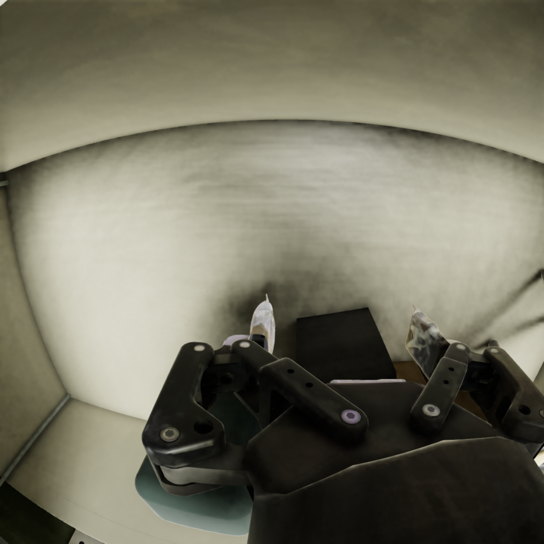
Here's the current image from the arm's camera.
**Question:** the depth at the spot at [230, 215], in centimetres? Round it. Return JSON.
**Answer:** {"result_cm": 20}

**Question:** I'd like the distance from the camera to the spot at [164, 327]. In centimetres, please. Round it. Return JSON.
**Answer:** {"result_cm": 24}

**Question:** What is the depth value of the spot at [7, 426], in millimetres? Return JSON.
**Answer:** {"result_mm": 183}

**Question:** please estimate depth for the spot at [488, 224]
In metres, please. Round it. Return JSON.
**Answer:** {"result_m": 0.18}

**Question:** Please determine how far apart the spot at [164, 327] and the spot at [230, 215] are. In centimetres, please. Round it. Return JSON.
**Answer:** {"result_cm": 12}

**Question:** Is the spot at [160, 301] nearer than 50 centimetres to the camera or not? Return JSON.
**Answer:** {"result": true}

